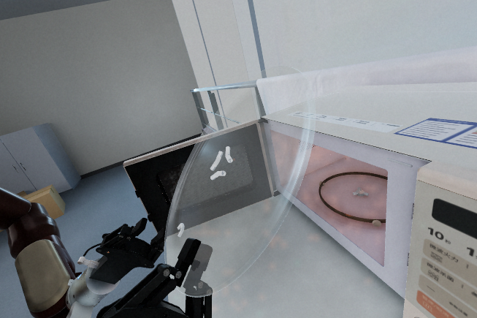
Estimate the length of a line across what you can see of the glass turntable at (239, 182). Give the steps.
True size ≈ 20.7 cm
Edges: (184, 293), (296, 68)
Apparent size = √((296 − 184)² + (293 − 68)²) = 251 px
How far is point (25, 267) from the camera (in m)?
0.358
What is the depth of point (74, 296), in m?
0.315
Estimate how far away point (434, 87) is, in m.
0.365
